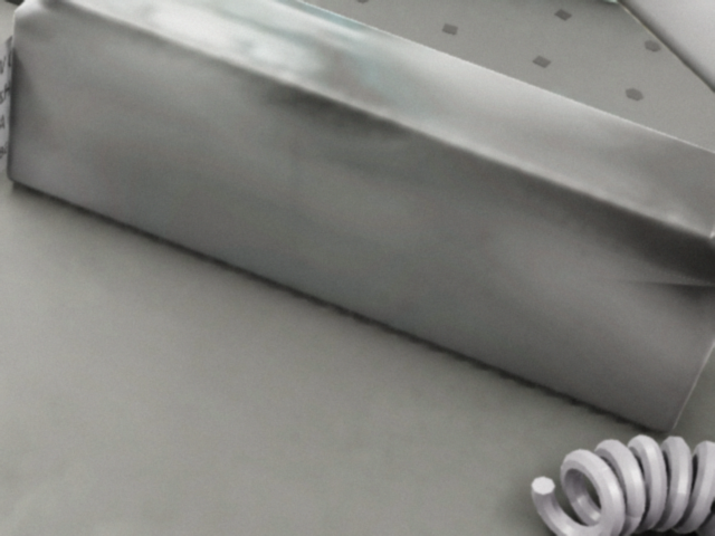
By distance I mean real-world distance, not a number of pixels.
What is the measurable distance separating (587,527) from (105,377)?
0.102 meters

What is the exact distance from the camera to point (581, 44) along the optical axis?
1.442 feet

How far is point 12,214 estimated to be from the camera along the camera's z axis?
367 millimetres

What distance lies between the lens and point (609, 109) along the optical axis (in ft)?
1.376

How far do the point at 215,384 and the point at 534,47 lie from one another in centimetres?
14.6

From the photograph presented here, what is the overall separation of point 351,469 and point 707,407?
8.7cm

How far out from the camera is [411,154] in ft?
1.085

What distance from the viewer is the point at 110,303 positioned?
0.353 m

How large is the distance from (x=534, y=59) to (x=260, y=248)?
0.109 metres

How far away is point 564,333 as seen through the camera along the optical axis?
0.346 meters

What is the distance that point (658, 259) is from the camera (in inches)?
12.84

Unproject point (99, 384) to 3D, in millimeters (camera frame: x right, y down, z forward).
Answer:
(-53, 24, 335)

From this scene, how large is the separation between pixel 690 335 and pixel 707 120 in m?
0.106

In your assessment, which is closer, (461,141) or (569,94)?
(461,141)

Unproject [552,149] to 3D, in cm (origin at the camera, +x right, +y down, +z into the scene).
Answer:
(3.9, -2.4, 32.9)

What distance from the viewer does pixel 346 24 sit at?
1.140 ft

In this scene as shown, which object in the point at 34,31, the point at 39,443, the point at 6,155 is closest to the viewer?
the point at 39,443

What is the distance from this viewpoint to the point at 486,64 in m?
0.424

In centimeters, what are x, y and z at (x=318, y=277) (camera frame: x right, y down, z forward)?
(-0.8, 0.2, 35.9)

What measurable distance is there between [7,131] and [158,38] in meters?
0.052

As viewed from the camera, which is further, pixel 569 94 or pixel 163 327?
pixel 569 94

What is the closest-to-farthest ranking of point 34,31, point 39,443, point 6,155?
point 39,443
point 34,31
point 6,155

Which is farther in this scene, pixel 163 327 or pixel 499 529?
pixel 163 327
